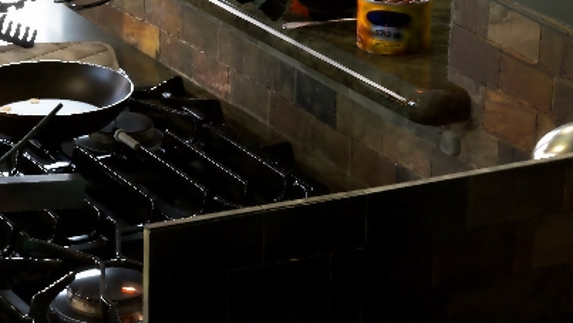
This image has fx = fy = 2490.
how far is the frying pan near (110, 97) from the opened tin can near (373, 30) in real life
I need it in meters. Round it. 0.4
I want to know how far the opened tin can near (373, 30) is from the camera. I need it in meters. Round it. 2.8
What's the distance to the frying pan near (110, 97) from the camera position? I need it in meters. Round it. 3.0
Could you check if the spot at pixel (350, 111) is closer to the camera than 2 metres? no
Please determine how far apart the spot at pixel (326, 222) and the spot at pixel (29, 100) are. I need it in meters. Round it. 1.0
does the camera sit more than 1 metre from the spot at pixel (204, 131) yes
what depth is the spot at pixel (300, 13) at
I need it in meters. Round it. 3.0
